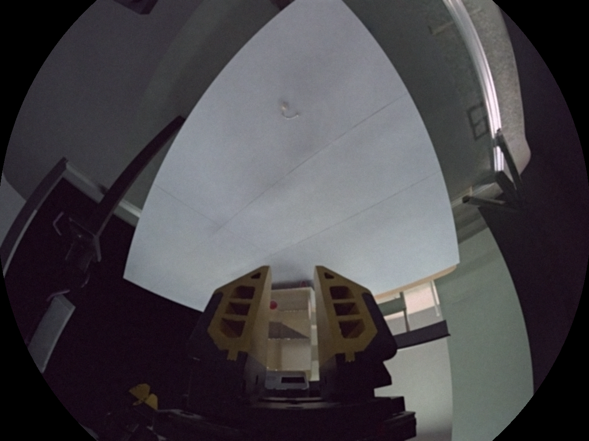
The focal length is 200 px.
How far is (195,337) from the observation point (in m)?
0.066

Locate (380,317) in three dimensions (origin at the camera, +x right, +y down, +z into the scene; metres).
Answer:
(0.038, 0.043, 0.077)

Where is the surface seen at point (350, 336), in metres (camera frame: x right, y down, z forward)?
(0.029, 0.060, 0.091)

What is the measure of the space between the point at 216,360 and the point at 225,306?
0.029 meters

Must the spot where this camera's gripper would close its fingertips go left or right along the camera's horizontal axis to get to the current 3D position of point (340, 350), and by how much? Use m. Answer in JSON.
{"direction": "right", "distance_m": 0.018}

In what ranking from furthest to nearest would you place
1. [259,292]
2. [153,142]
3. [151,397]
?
1. [153,142]
2. [151,397]
3. [259,292]

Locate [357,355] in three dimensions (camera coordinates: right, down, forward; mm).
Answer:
(23, 50, 61)

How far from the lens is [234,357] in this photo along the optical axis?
60mm

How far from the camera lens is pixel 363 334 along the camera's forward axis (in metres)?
0.070

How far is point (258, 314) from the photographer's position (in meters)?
0.084

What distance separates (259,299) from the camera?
9.0cm

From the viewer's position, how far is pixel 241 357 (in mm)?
60

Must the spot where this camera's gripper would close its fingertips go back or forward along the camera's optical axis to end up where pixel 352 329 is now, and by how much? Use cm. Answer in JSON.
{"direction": "back", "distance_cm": 3.6}

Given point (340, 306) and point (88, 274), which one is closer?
point (340, 306)

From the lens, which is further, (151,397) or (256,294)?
(151,397)

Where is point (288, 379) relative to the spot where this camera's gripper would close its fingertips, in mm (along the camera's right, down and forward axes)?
(-4, 110, 18)

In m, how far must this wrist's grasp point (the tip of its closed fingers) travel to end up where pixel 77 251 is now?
0.513

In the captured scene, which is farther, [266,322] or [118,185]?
[118,185]

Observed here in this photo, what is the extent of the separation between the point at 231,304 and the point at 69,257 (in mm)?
504

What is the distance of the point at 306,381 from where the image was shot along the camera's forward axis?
12.0 cm

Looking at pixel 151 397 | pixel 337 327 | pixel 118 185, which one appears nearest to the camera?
pixel 337 327

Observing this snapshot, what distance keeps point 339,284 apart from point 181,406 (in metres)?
0.101

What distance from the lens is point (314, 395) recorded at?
11.2 centimetres

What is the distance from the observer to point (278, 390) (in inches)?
4.21
